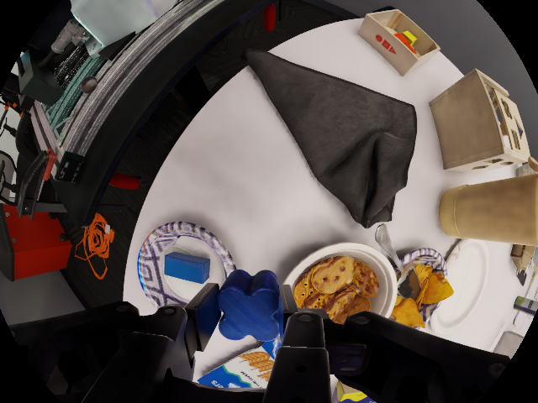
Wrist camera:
Which direction, left or right, aligns the end effector with the black cloth located at (369, 152)? Use a full sentence.
Relative to the end effector, the black cloth located at (369, 152) falls on the right.
Side of the wooden toy box located at (462, 123) with respect to the end effector: left or right? Use a full sentence.
With the gripper as reference, the wooden toy box located at (462, 123) sits to the right.
How far is the tan water bottle located at (469, 204) from the end of the gripper fingers? Use a full sentence.
The gap between the jaw tips and the tan water bottle located at (469, 204) is about 0.320 m.
